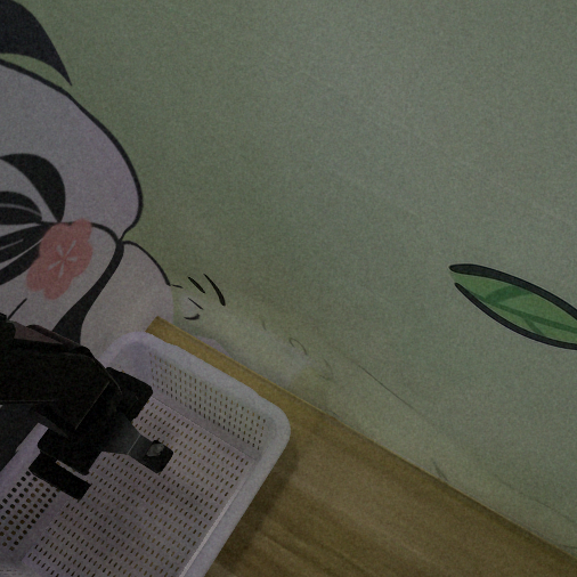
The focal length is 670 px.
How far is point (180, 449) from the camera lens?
2.991 feet

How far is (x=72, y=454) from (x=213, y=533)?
180 mm

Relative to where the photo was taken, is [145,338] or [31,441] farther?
[145,338]

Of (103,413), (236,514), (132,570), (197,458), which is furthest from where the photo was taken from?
(197,458)

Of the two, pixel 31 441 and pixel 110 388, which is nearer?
pixel 110 388

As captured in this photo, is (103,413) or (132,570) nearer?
(103,413)

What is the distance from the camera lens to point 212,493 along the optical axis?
880 millimetres

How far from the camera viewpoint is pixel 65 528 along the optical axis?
86.2 centimetres

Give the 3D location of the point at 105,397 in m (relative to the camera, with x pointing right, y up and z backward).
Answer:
(-0.193, -0.115, -0.711)

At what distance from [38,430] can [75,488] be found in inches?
4.77

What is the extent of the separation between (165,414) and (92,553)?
0.20 m

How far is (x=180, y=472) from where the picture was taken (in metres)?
0.90

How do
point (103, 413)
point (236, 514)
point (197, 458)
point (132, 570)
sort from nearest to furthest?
point (103, 413)
point (236, 514)
point (132, 570)
point (197, 458)

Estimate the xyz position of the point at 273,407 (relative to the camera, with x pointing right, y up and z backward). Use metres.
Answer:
(-0.019, -0.148, -0.838)

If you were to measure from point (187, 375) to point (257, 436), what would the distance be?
0.393 ft

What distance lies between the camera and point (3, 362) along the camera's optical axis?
0.49m

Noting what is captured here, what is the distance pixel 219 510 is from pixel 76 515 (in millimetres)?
184

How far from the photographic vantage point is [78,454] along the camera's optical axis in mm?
729

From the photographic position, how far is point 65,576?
83.2 cm

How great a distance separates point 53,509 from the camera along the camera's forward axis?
2.853 ft

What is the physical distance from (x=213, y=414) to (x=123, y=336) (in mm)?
158

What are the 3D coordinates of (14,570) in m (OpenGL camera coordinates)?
(-0.330, -0.339, -0.814)

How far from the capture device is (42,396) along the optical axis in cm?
57.7
